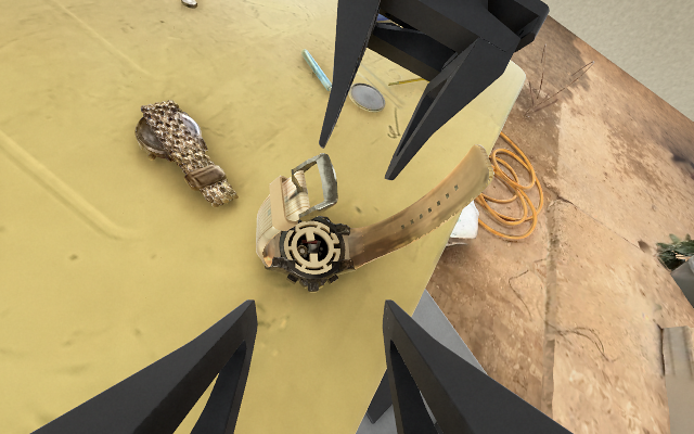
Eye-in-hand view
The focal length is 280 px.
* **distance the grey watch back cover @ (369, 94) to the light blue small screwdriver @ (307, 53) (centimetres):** 6.9
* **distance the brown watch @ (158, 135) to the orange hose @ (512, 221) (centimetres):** 140.2
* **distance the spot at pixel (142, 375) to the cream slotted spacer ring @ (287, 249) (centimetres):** 11.0
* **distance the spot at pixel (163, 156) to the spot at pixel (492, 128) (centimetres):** 32.8
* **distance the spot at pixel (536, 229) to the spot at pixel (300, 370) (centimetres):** 153.1
